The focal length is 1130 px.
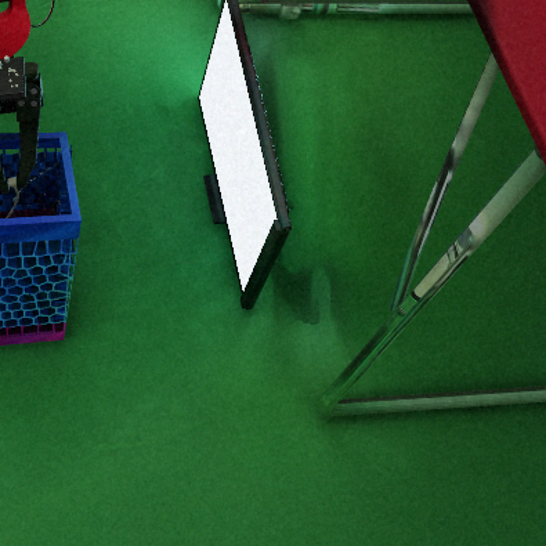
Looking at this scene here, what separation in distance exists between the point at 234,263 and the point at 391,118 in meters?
0.26

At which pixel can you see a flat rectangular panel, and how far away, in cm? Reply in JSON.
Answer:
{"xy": [241, 112], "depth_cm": 102.6}

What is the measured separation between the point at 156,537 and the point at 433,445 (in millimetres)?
274

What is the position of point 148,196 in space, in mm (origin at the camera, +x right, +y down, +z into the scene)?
(-125, -76, 1131)

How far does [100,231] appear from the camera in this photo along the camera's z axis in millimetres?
1104

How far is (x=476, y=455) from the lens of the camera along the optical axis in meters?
1.08

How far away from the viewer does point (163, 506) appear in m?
1.00

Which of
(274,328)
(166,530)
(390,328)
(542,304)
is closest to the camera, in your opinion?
(390,328)

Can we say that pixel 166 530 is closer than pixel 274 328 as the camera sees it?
Yes

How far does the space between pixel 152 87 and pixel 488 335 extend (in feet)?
1.41

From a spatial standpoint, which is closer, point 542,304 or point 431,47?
point 542,304

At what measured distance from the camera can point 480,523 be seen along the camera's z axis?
1.06 metres

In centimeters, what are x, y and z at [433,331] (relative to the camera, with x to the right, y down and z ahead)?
(15.7, 5.7, 113.1)

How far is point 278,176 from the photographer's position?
96.2 cm

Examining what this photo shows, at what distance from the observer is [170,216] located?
112.7cm

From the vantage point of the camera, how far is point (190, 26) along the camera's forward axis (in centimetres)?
123.1

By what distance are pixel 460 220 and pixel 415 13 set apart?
0.26 metres

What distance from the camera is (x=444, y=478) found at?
1067 mm
